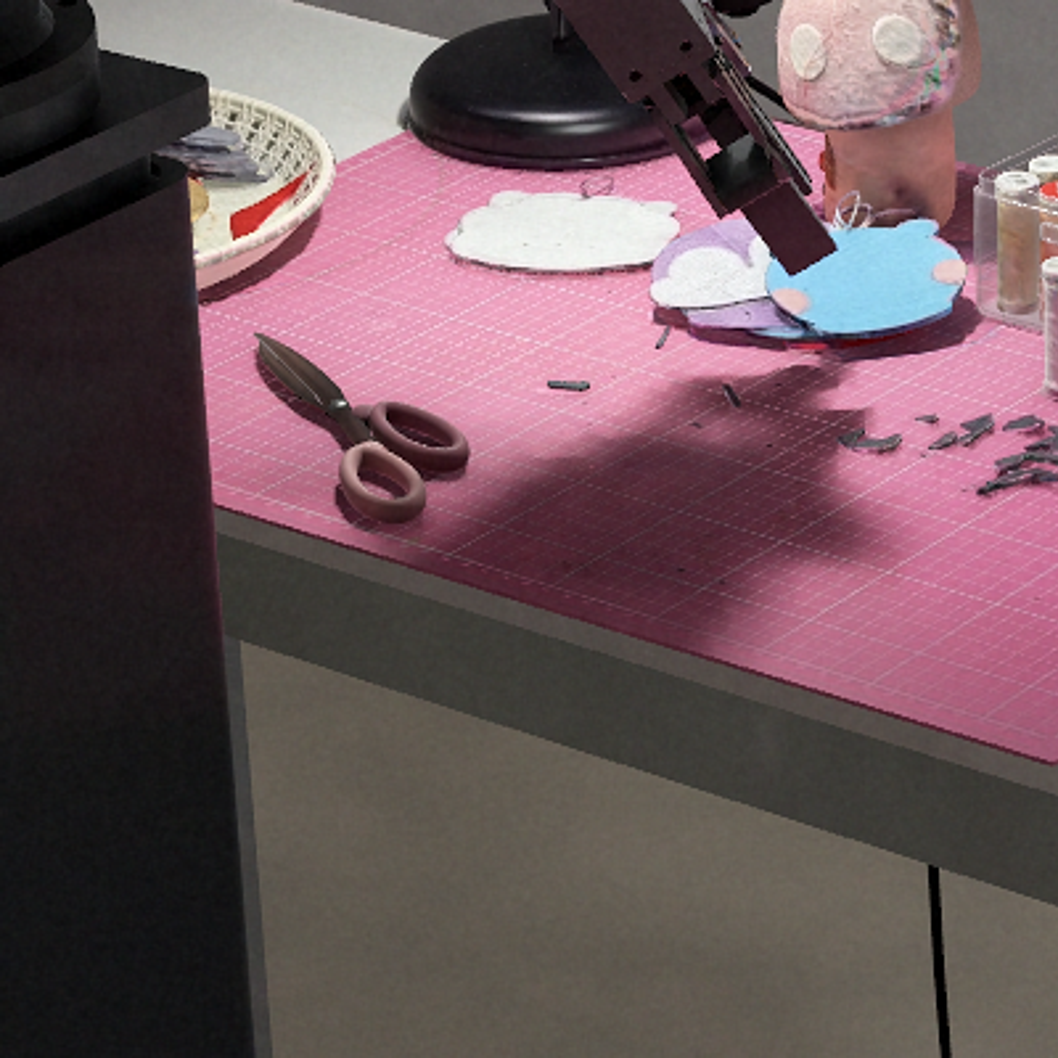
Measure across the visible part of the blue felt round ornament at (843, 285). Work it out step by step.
Physical span ~ 8.4 cm
Edges: (769, 296), (967, 268)
Span in pixels = sqrt((967 - 769)**2 + (296 - 268)**2) = 200 px
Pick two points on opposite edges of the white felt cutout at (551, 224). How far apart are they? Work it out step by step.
Physical span ~ 9.7 cm
Edges: (458, 224), (679, 224)
Span in pixels = 679 - 458 = 221 px
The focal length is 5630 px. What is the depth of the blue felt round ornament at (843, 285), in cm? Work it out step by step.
Depth = focal length * physical span / span in pixels = 5630 * 8.4 / 200 = 236.5 cm
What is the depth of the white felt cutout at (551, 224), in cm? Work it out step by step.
Depth = focal length * physical span / span in pixels = 5630 * 9.7 / 221 = 247.1 cm
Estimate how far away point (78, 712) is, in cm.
181.2
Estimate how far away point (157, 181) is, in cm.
179.4
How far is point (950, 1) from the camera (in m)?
2.389
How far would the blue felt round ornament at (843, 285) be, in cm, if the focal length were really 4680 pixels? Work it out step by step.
Depth = focal length * physical span / span in pixels = 4680 * 8.4 / 200 = 196.6 cm
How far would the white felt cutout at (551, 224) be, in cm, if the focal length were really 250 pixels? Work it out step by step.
Depth = focal length * physical span / span in pixels = 250 * 9.7 / 221 = 11.0 cm
